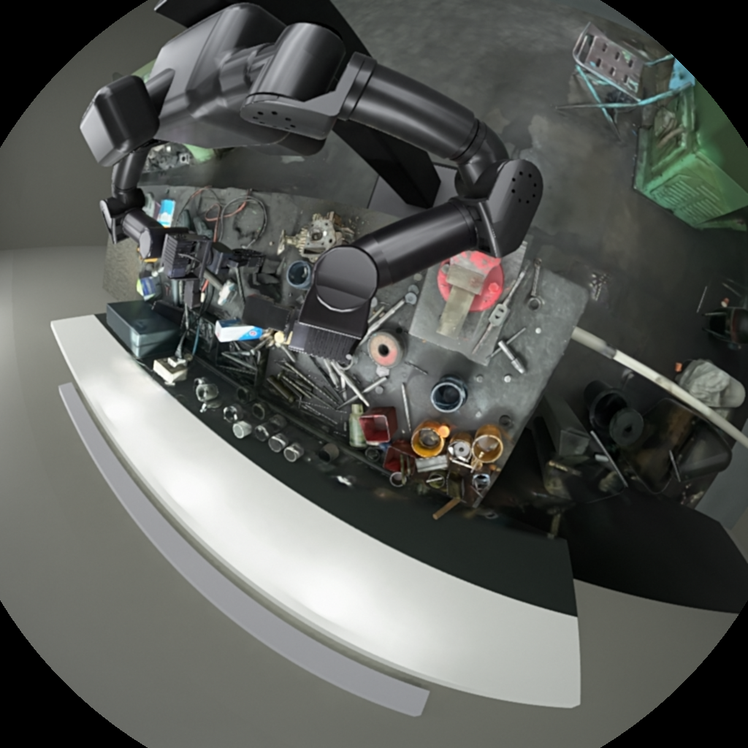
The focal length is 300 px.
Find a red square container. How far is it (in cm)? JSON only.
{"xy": [376, 423], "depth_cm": 85.1}
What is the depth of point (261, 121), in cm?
24.6
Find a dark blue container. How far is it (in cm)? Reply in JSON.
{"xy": [454, 397], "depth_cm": 71.0}
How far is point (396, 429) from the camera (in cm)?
81.3
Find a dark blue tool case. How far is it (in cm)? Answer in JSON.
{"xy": [159, 336], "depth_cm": 94.0}
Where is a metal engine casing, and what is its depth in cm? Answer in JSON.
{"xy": [318, 238], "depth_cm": 71.9}
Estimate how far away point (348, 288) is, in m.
0.318
